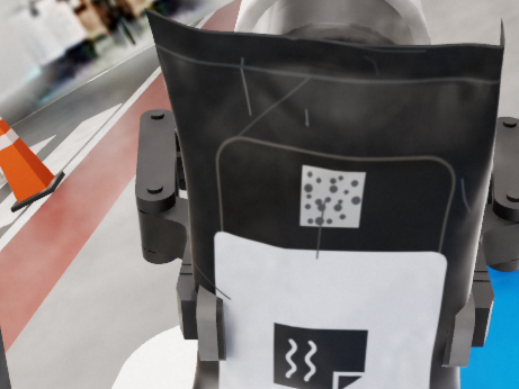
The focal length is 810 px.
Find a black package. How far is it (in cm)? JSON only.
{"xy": [349, 139], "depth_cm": 17.7}
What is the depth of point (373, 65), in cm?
17.6
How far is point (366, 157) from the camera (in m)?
0.178
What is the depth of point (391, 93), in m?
0.177
